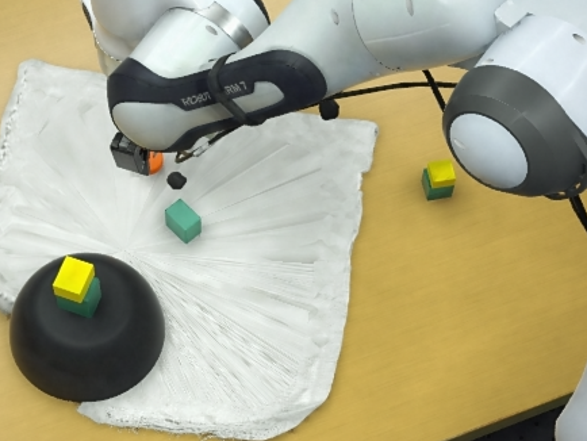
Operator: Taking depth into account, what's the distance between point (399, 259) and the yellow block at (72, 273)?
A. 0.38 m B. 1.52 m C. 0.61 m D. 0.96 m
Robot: A
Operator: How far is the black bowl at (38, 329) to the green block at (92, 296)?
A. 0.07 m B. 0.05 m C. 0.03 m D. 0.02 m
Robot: A
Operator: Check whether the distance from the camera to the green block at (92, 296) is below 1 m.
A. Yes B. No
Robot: B
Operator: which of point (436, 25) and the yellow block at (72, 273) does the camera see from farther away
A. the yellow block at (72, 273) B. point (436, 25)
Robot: A
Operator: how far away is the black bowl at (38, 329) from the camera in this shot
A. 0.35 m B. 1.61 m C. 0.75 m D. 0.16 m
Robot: B
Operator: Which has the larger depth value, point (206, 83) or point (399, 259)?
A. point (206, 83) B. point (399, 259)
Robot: B
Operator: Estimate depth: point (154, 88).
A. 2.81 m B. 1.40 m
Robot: B
